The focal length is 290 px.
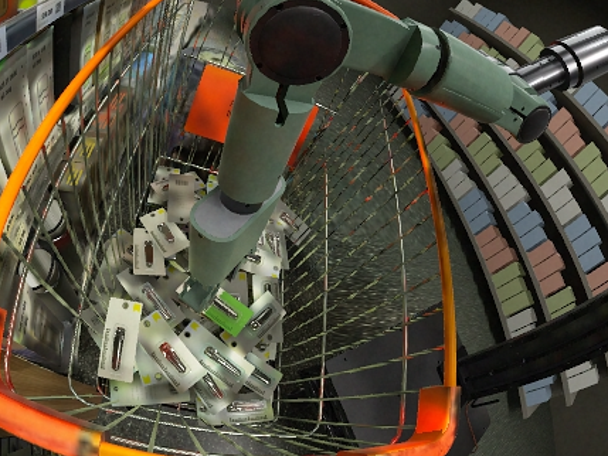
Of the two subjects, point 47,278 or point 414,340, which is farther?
point 414,340

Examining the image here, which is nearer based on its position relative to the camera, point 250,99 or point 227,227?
point 250,99

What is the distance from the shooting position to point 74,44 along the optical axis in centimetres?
38.0

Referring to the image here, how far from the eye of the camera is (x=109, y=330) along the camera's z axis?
1.073ft

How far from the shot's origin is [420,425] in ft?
0.657

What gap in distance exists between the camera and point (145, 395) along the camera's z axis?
321 mm

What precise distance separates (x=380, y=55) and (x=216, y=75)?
0.460m

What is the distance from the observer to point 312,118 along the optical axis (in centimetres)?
61.7

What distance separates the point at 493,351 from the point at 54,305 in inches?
43.59

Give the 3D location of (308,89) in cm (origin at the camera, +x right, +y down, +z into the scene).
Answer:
(0.3, -7.9, 15.2)

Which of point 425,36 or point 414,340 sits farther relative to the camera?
point 414,340

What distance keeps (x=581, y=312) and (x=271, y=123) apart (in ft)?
2.566

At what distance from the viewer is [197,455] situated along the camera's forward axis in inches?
5.66

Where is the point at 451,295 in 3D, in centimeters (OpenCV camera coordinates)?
(14.1, 6.2, 24.5)

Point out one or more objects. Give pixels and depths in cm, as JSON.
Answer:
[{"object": "wire shopping cart", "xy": [48, 432], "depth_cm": 7.2}, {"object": "white nail clipper packet", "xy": [122, 340], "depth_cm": 31.9}]

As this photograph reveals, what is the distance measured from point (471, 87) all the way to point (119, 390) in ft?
1.759

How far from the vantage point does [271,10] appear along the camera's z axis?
0.353 feet

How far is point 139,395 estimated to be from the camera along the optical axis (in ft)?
1.039
